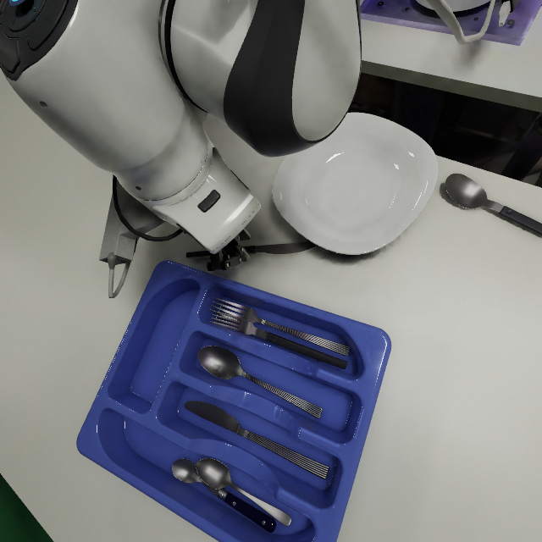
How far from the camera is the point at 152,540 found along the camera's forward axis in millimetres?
419

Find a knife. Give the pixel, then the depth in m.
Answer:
[289, 246], 0.488 m

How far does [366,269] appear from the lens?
453 millimetres

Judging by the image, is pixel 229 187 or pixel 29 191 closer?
pixel 229 187

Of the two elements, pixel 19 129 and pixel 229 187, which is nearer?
pixel 229 187

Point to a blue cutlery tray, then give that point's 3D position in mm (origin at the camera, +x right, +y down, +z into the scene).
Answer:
(130, 427), at (-202, 226, 469)

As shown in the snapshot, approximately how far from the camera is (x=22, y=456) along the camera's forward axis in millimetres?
500

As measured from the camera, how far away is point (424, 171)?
43.7 centimetres

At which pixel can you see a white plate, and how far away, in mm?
[385, 171], 483 mm

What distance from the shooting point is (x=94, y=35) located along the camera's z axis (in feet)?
0.556

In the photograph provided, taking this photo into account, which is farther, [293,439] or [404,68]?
[404,68]

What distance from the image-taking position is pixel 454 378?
0.389 m

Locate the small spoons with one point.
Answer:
(183,470)

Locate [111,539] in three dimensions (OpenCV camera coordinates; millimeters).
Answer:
(-212, 356, 432)

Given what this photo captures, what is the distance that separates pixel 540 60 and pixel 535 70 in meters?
0.019

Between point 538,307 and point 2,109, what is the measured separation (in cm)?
113.5

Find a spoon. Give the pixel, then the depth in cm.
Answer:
(221,368), 45.8 cm

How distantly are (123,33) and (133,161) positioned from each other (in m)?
0.074

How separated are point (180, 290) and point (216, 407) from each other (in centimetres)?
17.9

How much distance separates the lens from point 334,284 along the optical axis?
0.458 meters

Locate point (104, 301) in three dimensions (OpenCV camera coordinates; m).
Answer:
(-0.280, 0.052, 0.547)

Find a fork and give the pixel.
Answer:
[250, 327]

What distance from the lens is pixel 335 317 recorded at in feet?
1.312
